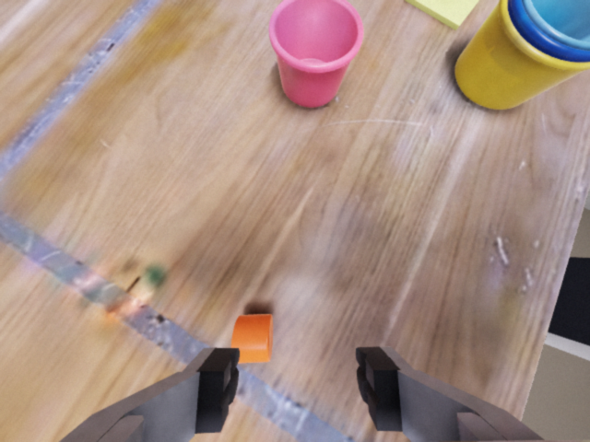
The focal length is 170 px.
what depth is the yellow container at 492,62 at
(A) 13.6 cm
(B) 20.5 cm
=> A
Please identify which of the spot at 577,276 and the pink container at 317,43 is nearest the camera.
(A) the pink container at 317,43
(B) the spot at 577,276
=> A
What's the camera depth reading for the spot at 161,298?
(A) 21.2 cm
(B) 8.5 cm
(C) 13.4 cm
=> C
